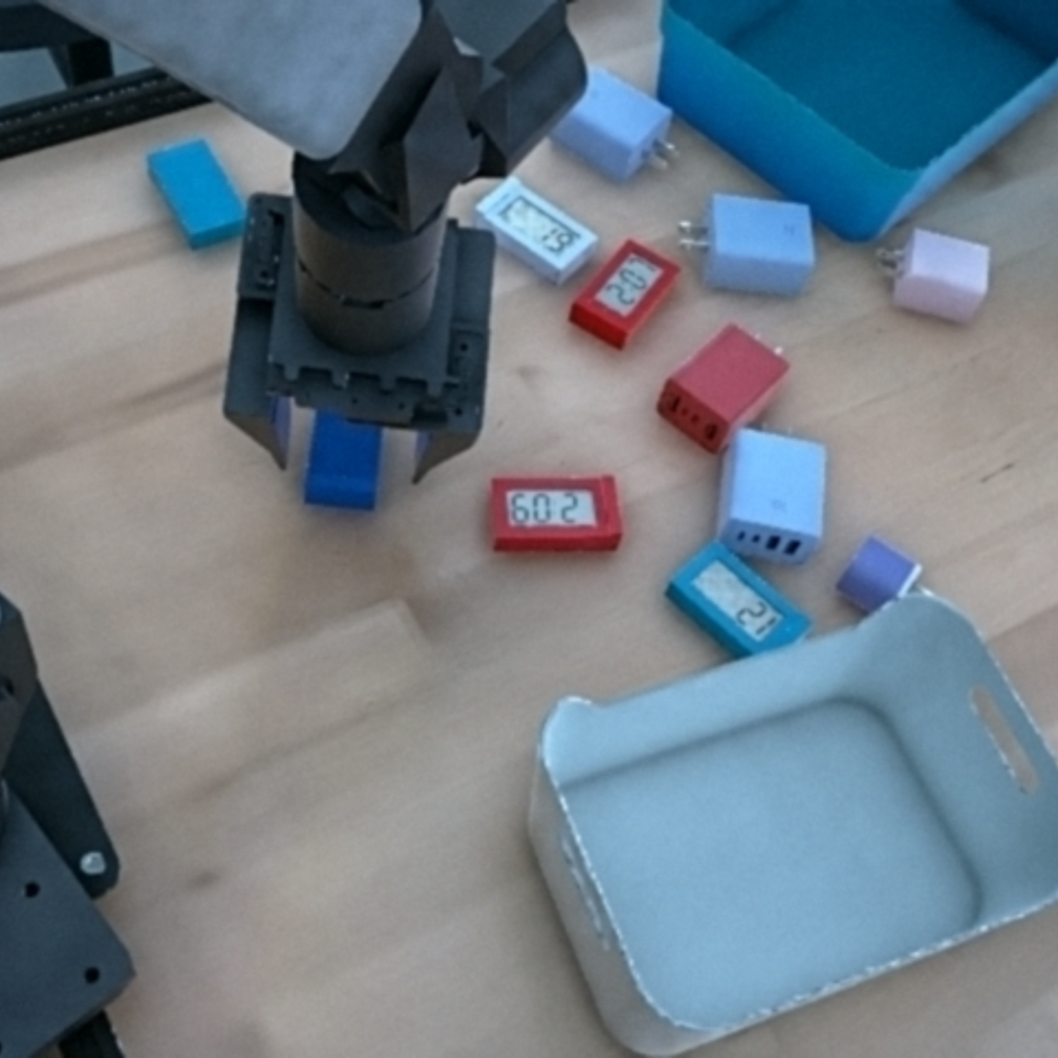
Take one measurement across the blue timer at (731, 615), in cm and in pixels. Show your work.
True size ≈ 3.6 cm
Opposite edges: (713, 638), (761, 580)
Size in pixels = √((761 - 713)² + (638 - 580)²) = 75 px
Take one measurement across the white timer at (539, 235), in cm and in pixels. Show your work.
True size ≈ 6.2 cm
Opposite edges: (487, 198), (579, 264)
Size in pixels = √((579 - 487)² + (264 - 198)²) = 113 px
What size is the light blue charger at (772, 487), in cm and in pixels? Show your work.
True size ≈ 6.0 cm
Opposite edges: (765, 559), (778, 436)
Size in pixels = √((778 - 765)² + (559 - 436)²) = 124 px
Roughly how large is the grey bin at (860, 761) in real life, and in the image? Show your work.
True size ≈ 20.4 cm
Opposite edges: (555, 902), (1029, 716)
Size in pixels = √((1029 - 555)² + (902 - 716)²) = 509 px
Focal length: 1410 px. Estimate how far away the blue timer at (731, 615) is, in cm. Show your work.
Distance from the camera = focal length · true size / size in pixels = 1410 · 3.6 / 75 = 67.7 cm
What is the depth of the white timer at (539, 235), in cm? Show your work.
Distance from the camera = focal length · true size / size in pixels = 1410 · 6.2 / 113 = 77.4 cm
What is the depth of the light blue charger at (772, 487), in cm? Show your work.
Distance from the camera = focal length · true size / size in pixels = 1410 · 6.0 / 124 = 68.2 cm
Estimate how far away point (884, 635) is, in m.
0.61
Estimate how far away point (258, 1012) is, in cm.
55.1
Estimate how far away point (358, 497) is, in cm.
66.6
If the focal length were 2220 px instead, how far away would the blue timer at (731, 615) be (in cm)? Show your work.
Distance from the camera = focal length · true size / size in pixels = 2220 · 3.6 / 75 = 106.6 cm
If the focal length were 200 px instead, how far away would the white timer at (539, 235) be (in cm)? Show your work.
Distance from the camera = focal length · true size / size in pixels = 200 · 6.2 / 113 = 11.0 cm
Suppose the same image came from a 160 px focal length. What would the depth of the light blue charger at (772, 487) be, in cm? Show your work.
Distance from the camera = focal length · true size / size in pixels = 160 · 6.0 / 124 = 7.7 cm
